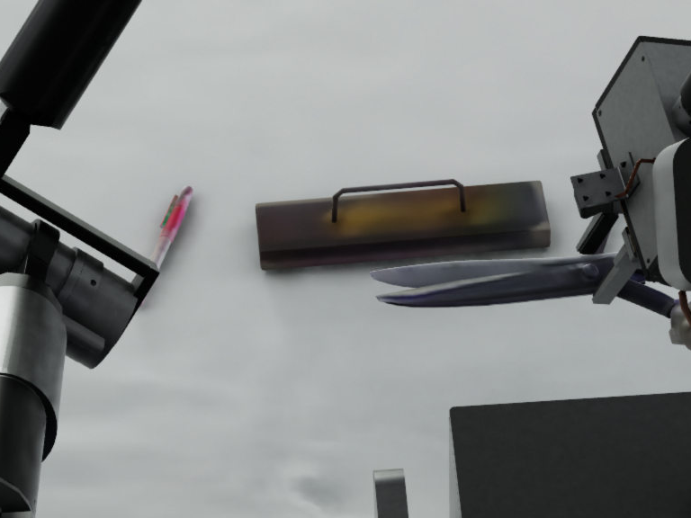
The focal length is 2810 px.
(1) Between the dark brown block located at <435, 220> and the point at <679, 224>, what's closest to the camera?
Solution: the point at <679, 224>
(2) Could you estimate how far the point at <608, 90> is from the camera? I need it in m. Roughly is fine.
Solution: 2.0 metres
(3) Need depth of the point at <510, 165> from the camera. I need it in m. Roughly is fine.
Solution: 2.3 metres
(4) How far from the camera would you say the point at <313, 61> is? I need it in m. Roughly is fine.
Solution: 2.4 metres
(5) Estimate, in the real 3D scene, the distance from the point at <187, 459> to the dark brown block located at <435, 220>. I need it in m. Roughly is fine.
Solution: 0.3 metres
(6) How far is the point at <313, 61> located from the point at <608, 90>? I need it in m. Roughly is fine.
Solution: 0.5 metres
(7) From the camera's point of view, is the point at <301, 77> more than 5.9 metres away? True or false?
Solution: false
